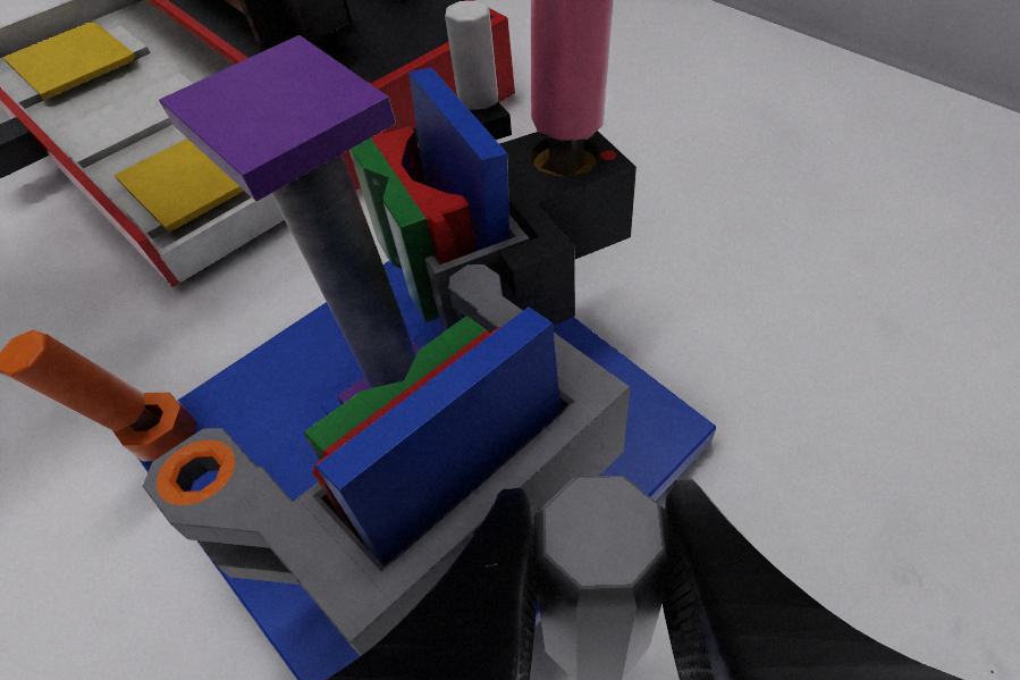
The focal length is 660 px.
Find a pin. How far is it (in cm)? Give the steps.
Position in the image: (51, 363)
Edges: (68, 408), (92, 362)
Apparent size = sqrt((92 - 68)^2 + (408 - 362)^2) = 52 px
Real size: about 1.5 cm
Distance from the camera = focal length * real size / apparent size = 660 * 1.5 / 52 = 19.0 cm
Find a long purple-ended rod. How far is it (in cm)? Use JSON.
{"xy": [288, 119], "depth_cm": 11.7}
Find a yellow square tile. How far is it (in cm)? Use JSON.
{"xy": [70, 68], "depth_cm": 34.6}
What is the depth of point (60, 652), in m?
0.201
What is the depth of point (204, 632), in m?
0.203
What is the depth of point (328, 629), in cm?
19.2
